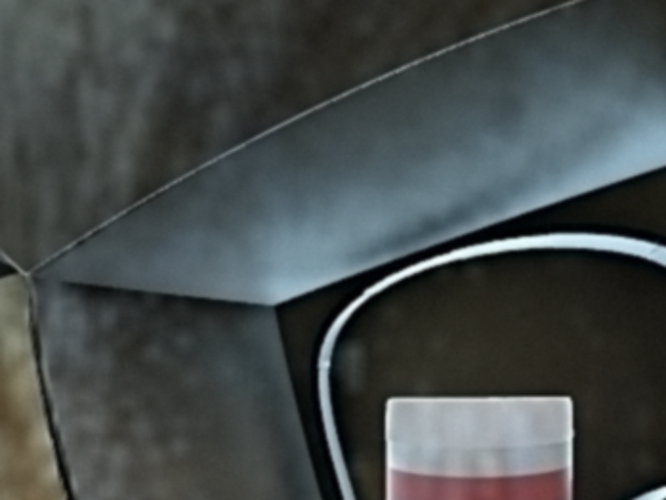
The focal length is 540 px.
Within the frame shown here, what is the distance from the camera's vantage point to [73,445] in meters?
0.118

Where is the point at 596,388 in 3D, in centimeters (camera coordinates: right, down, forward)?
(10.6, 5.7, 19.6)

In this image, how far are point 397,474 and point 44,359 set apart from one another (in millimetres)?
89

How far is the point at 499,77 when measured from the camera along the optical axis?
11.5cm

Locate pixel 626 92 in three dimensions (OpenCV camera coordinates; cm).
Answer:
(8.3, -4.7, 13.5)

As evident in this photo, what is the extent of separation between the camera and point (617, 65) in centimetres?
12.0

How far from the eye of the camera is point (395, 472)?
0.322 feet

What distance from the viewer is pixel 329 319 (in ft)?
0.716

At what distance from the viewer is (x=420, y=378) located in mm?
224

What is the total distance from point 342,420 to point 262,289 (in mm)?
69

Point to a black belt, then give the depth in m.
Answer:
(323, 424), 0.214 m

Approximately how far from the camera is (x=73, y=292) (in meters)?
0.139

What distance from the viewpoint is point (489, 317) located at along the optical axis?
218 mm

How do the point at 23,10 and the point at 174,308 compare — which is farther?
the point at 174,308

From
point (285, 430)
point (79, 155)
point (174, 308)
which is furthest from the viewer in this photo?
point (285, 430)

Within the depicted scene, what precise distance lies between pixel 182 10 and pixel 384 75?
40 millimetres

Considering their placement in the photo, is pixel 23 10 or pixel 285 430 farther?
pixel 285 430

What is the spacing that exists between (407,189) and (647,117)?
8.5 cm
